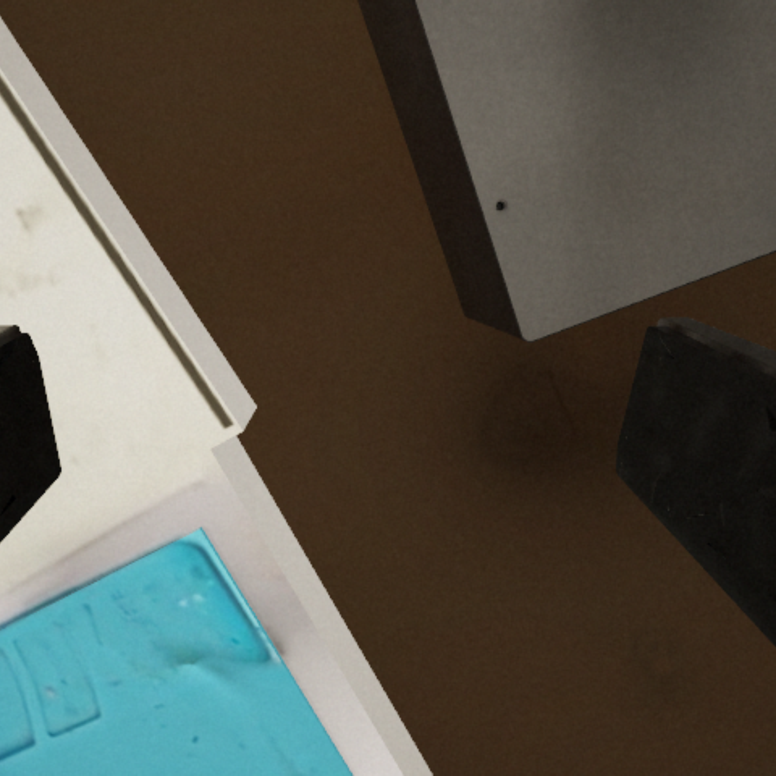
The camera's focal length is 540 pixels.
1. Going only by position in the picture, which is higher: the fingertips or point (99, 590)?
The fingertips are higher in the picture.
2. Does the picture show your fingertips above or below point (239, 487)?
The fingertips appear above point (239, 487) in the picture.
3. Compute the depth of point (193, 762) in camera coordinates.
That's 19.6 cm.
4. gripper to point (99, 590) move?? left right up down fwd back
The fingertips need to go 7.8 cm to the left, 10.0 cm down and 6.6 cm forward.
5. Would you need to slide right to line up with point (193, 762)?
no
